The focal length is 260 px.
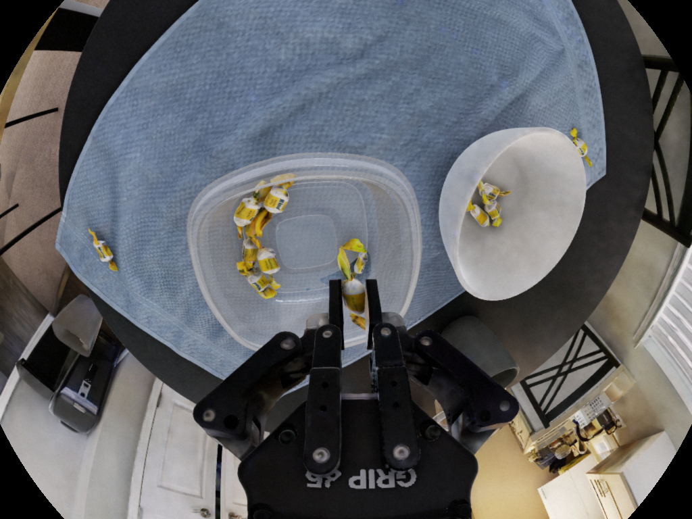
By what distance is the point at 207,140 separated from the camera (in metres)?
0.175

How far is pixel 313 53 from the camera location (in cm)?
15.4

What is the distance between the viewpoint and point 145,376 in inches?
46.45

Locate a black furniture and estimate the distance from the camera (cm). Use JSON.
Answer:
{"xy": [58, 209], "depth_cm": 68.2}

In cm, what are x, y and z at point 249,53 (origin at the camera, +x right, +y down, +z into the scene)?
(-7.1, -15.2, 14.4)

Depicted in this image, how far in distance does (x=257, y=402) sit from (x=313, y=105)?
19.4cm

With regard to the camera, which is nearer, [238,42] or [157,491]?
[238,42]

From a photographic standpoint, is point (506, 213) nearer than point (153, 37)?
No

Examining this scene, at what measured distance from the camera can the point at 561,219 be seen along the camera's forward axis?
0.205m

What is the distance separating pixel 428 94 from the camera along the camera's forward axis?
18.1 cm

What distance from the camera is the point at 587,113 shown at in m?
0.195

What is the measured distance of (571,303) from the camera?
1.381 feet

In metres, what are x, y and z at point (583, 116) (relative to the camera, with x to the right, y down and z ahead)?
(0.294, -0.177, 0.197)

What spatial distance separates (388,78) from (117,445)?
1.731 m

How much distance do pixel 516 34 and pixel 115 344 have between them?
6.911 feet

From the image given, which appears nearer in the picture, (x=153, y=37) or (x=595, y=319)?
(x=153, y=37)

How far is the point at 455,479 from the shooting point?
0.200ft

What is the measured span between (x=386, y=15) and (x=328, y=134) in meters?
0.113

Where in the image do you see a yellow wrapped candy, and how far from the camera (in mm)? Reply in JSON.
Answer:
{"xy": [349, 291], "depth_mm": 150}
